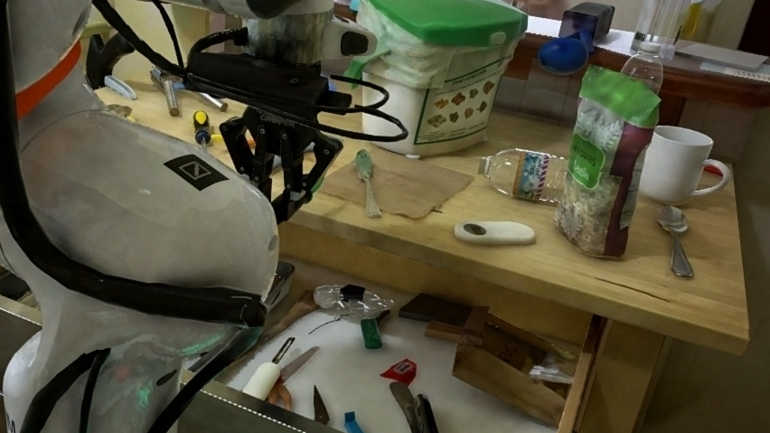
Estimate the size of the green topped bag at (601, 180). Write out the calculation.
Real size ≈ 21.4 cm
Opposite edges: (585, 253), (626, 75)
Size in the image = √((626 - 585)² + (253 - 75)²) = 183 px
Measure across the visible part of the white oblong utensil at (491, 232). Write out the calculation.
Real size ≈ 10.3 cm
Opposite edges: (454, 232), (534, 232)
Size in the image = 534 - 454 = 80 px
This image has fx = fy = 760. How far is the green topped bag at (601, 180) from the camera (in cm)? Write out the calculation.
Distance = focal length · real size / size in the image = 760 · 21.4 / 183 = 88.9 cm
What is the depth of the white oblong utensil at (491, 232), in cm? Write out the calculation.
Distance = focal length · real size / size in the image = 760 · 10.3 / 80 = 97.9 cm
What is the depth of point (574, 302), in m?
0.855
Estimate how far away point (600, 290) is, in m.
0.852
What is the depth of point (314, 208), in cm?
98.4
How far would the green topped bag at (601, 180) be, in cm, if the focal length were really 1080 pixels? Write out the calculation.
Distance = focal length · real size / size in the image = 1080 · 21.4 / 183 = 126.3 cm
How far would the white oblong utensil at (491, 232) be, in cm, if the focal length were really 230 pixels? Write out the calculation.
Distance = focal length · real size / size in the image = 230 · 10.3 / 80 = 29.6 cm
